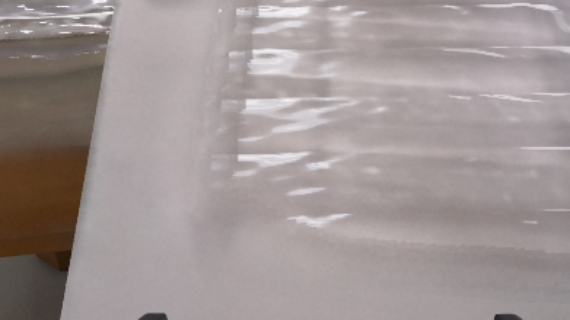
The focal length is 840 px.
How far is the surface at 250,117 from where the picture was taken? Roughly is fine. Estimated at 40cm.
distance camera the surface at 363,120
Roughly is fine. It's 40cm away.
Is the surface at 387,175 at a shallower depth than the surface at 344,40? Yep.
